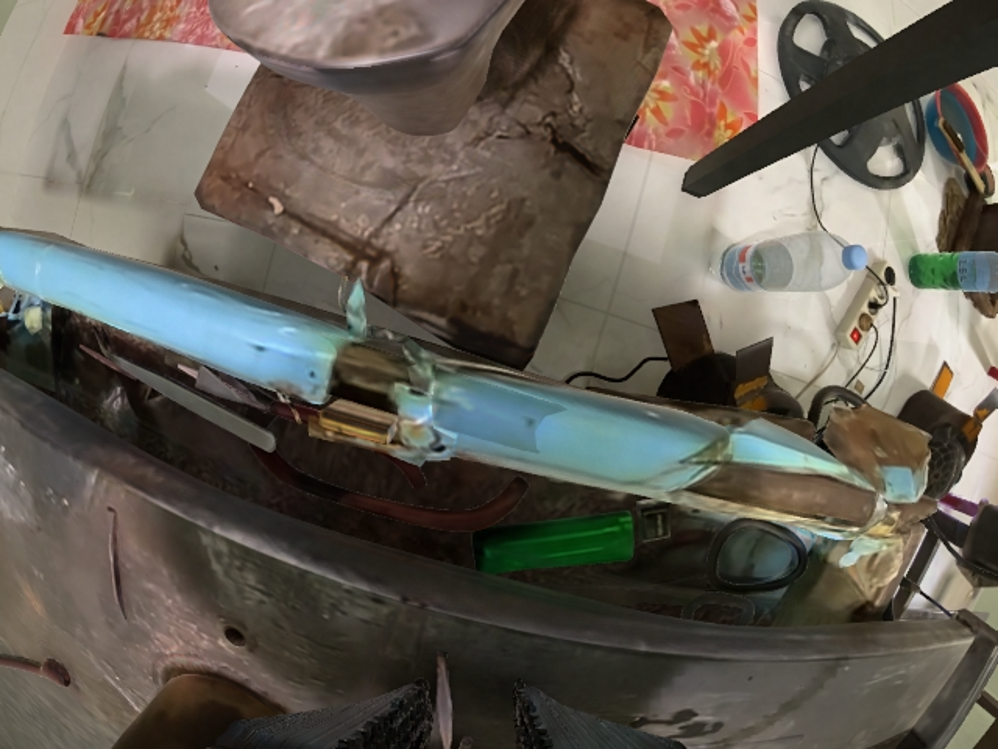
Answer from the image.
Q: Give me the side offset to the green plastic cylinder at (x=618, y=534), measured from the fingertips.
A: 5.8 cm to the right.
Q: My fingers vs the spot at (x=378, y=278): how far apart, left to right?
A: 3.4 cm to the left.
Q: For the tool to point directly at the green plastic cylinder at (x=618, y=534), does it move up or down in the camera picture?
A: Up.
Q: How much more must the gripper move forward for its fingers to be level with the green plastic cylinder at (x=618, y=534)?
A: Roughly 6.6 cm.
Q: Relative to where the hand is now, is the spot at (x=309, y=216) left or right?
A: Left.
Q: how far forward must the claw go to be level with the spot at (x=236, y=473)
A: Roughly 6.9 cm.
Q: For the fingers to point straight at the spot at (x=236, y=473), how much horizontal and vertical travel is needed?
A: 11.4 cm to the left / 5.9 cm up.
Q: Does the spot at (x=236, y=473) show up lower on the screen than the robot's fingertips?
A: No.
